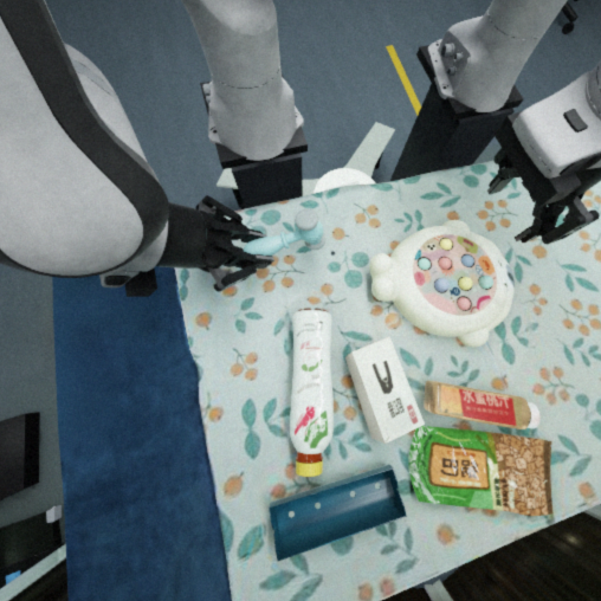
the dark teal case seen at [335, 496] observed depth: 45 cm
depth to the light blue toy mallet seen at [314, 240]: 45 cm
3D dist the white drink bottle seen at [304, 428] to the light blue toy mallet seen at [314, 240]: 26 cm
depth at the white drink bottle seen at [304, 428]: 42 cm
